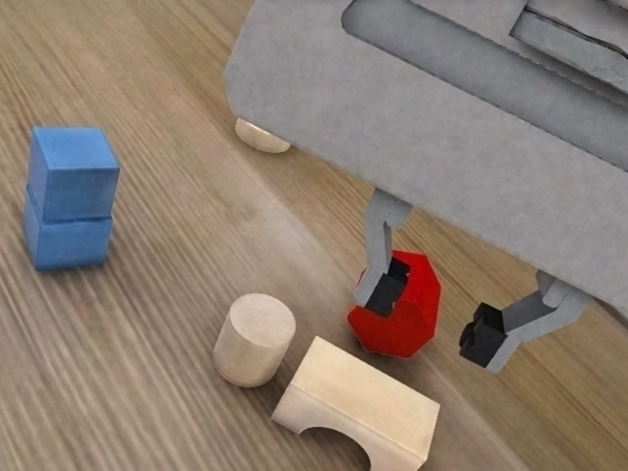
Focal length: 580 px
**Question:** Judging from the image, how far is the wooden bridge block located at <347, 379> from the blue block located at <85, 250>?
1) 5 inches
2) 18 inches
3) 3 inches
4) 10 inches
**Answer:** 1

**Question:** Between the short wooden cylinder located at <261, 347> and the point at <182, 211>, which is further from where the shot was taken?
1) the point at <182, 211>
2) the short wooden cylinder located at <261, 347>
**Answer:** 1

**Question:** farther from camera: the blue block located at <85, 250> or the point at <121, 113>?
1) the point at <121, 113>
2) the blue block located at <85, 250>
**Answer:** 1

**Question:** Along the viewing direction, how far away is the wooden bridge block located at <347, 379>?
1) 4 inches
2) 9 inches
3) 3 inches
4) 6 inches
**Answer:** 2

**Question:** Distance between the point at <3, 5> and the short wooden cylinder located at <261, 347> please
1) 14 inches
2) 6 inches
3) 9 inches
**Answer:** 1

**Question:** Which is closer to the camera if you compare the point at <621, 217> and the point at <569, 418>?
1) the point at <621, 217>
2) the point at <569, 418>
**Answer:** 1

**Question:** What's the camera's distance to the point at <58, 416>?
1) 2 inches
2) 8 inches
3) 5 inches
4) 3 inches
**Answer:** 2

